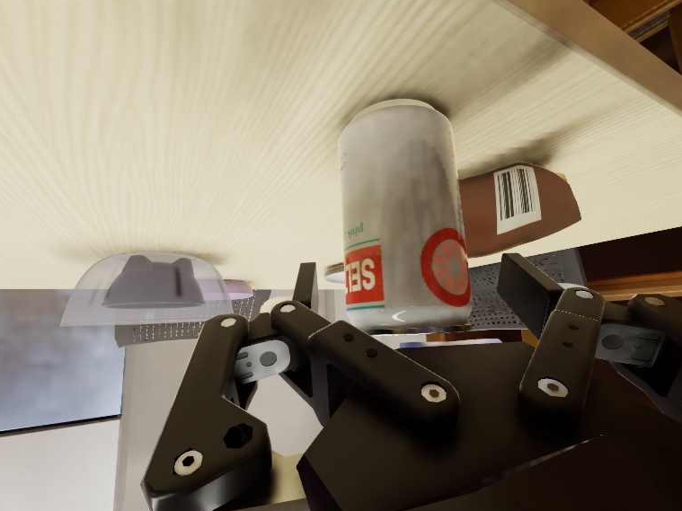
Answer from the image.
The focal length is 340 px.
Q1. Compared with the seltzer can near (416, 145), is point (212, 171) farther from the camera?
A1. Yes.

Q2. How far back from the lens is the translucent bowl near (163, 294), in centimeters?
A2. 39.0 cm or so.

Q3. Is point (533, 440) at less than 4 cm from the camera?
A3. No.

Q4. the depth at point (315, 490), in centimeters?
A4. About 6.4 cm from the camera.

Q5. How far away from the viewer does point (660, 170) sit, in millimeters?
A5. About 254 mm from the camera.

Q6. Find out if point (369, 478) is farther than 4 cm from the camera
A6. Yes.

